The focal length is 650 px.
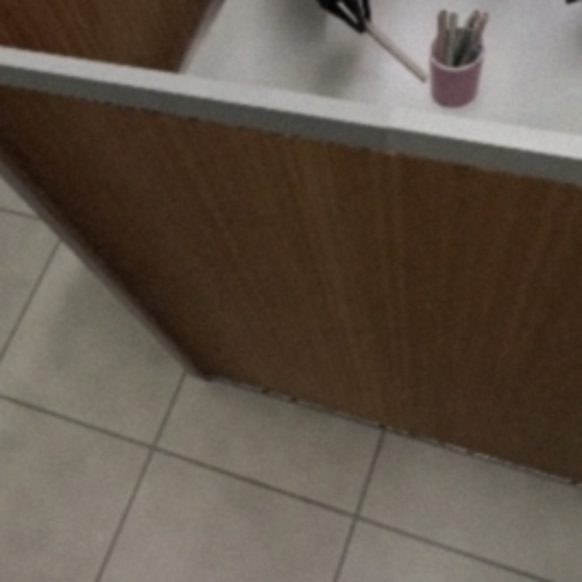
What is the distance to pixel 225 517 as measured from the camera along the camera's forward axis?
167.6cm

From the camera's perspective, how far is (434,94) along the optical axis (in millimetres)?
1213

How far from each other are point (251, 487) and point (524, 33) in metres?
1.204

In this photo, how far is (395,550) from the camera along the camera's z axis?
1.562 m

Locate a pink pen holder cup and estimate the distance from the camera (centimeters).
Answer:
(450, 81), 116.0 centimeters

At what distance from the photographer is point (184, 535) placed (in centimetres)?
167.4

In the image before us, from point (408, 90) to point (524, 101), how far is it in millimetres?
203

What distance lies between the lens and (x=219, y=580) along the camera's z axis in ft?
5.257

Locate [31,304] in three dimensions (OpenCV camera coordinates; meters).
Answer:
(-0.831, 0.054, 2.104)

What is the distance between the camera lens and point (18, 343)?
2.045 metres

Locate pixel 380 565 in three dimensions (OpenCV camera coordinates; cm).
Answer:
(22.1, 68.8, 155.1)

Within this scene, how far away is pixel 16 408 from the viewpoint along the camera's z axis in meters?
1.941

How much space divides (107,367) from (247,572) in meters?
0.743

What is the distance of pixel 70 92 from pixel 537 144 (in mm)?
514

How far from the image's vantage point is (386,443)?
1692 millimetres
